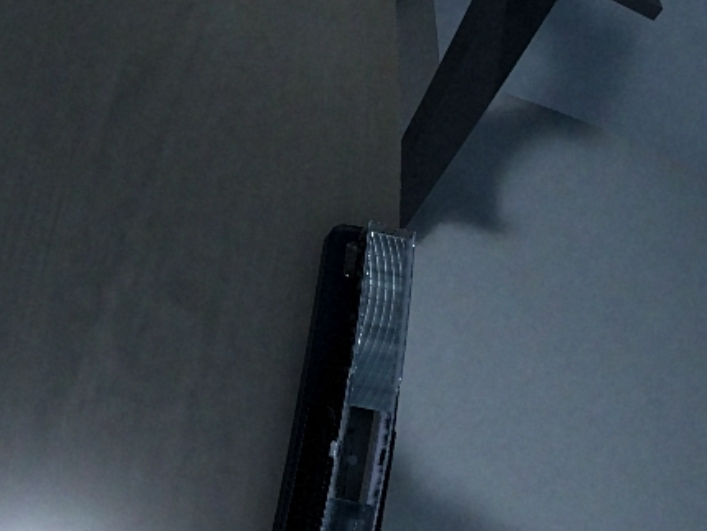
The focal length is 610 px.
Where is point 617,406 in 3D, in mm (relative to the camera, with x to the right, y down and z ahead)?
(537, 245, 1119)

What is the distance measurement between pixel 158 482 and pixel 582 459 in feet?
3.450

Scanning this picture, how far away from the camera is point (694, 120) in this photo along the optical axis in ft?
4.338

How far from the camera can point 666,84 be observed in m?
1.243

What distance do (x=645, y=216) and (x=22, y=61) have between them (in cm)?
139.7

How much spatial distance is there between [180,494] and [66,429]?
4.2cm

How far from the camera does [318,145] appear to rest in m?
0.236

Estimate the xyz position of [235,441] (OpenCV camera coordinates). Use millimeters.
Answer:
(-36, 55, 182)

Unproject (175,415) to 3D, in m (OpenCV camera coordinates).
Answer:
(-0.056, 0.047, 0.180)

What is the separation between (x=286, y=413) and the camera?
190 mm

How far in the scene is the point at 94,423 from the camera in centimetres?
17.2

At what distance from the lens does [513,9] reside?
45.5 cm

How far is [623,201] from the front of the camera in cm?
134.0

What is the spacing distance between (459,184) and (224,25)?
997 mm

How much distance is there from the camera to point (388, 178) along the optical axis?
9.36 inches

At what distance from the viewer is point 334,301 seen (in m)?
0.199

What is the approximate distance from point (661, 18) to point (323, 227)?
1.197m

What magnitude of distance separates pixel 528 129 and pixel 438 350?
59.7 centimetres
